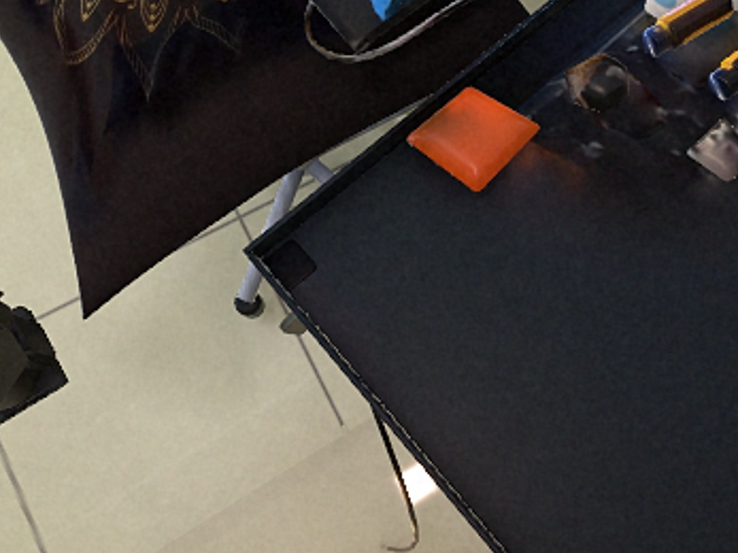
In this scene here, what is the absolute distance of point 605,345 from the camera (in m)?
0.449

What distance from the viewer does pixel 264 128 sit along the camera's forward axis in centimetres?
72.0

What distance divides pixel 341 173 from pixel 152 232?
1.036 ft

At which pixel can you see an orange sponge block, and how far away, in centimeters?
(471, 141), 45.5 centimeters

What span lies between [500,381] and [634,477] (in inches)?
3.41

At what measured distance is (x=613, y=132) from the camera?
475 millimetres

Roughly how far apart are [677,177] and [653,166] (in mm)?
14

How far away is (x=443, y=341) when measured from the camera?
0.458 meters

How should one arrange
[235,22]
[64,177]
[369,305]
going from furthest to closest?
[64,177] > [235,22] > [369,305]

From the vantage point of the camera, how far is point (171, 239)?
74.0cm

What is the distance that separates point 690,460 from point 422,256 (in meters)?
0.182

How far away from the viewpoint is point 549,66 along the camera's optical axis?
48.7cm

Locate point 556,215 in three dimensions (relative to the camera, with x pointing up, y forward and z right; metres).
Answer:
(0.034, 0.468, 0.106)

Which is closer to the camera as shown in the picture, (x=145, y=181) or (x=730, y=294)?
(x=730, y=294)

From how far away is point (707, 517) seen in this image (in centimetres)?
42.5

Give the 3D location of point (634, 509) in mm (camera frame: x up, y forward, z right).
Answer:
(-122, 429, 140)

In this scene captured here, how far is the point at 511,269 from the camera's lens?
1.521 feet

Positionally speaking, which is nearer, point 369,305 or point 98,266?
point 369,305
